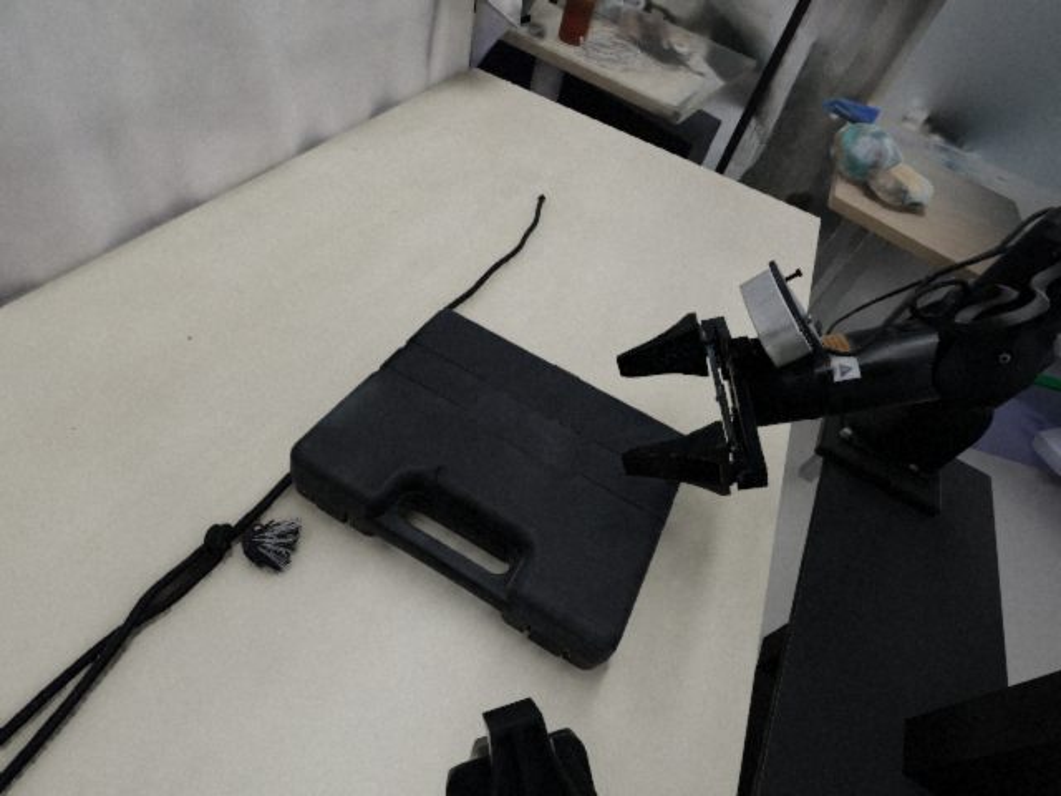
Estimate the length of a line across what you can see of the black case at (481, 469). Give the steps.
True size ≈ 26.3 cm
Edge pixels: (346, 396), (650, 561)
Size in pixels = sqrt((650 - 346)^2 + (561 - 396)^2) = 346 px
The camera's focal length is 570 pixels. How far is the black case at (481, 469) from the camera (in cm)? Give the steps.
Depth = focal length * true size / size in pixels = 570 * 26.3 / 346 = 43.3 cm
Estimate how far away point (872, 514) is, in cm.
55.0
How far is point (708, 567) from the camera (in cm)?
48.7
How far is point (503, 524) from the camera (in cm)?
40.9
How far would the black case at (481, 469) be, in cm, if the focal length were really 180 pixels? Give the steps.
Depth = focal length * true size / size in pixels = 180 * 26.3 / 346 = 13.7 cm
